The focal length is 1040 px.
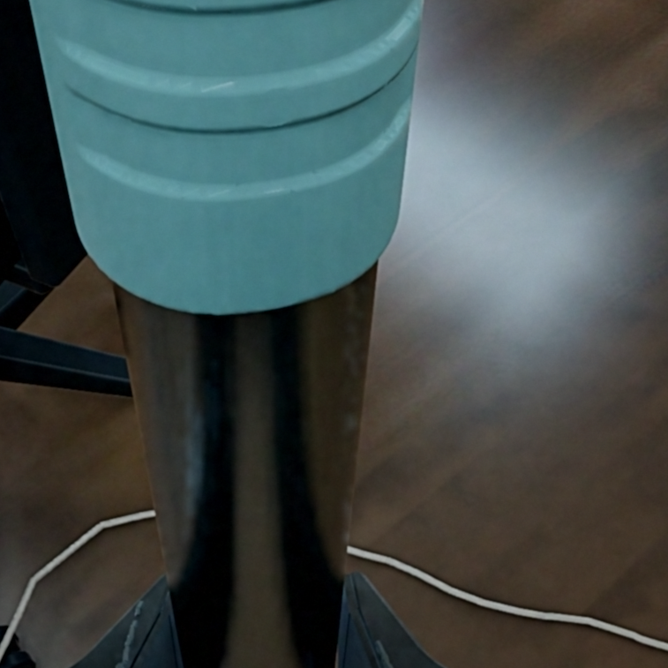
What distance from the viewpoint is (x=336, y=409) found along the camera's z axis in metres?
0.088

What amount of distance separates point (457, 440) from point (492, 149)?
520 millimetres

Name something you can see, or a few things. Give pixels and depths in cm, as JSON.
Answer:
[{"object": "mop", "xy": [170, 122], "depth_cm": 6.0}]

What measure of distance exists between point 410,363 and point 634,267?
34.5 cm

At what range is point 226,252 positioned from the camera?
0.067 m

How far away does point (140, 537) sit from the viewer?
1131mm

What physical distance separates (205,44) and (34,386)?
1259 mm

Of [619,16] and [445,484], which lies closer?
[445,484]

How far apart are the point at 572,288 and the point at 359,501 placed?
16.88 inches

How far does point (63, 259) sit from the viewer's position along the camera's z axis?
2.400ft

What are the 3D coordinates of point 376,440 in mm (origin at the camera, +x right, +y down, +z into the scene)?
(50, 125, 1213)

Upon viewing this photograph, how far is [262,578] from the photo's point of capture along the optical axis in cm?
10.5

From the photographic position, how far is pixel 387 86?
6.5 cm

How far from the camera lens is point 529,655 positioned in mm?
1048

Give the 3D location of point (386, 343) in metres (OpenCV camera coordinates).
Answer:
(0.065, 0.012, 1.306)

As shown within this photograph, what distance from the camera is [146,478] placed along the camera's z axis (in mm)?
1179

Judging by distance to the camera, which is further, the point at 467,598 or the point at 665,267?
the point at 665,267

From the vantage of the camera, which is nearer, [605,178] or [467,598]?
[467,598]
